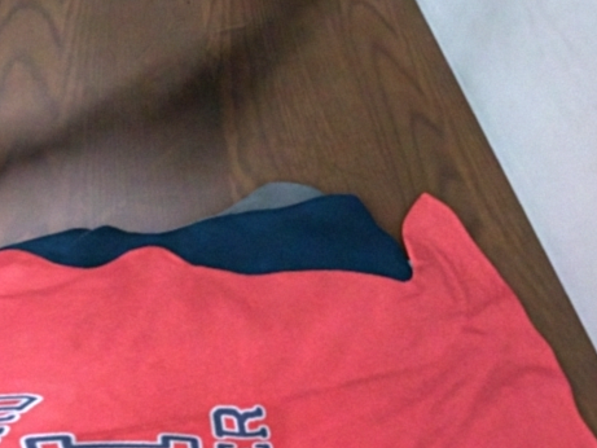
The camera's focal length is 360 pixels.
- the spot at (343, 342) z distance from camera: 33 cm.
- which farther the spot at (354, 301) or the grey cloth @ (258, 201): The grey cloth @ (258, 201).
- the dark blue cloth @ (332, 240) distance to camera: 38 cm.
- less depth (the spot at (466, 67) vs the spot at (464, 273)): The spot at (464, 273).
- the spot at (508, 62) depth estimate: 41 cm.
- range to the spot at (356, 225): 39 cm.
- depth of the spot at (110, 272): 35 cm.
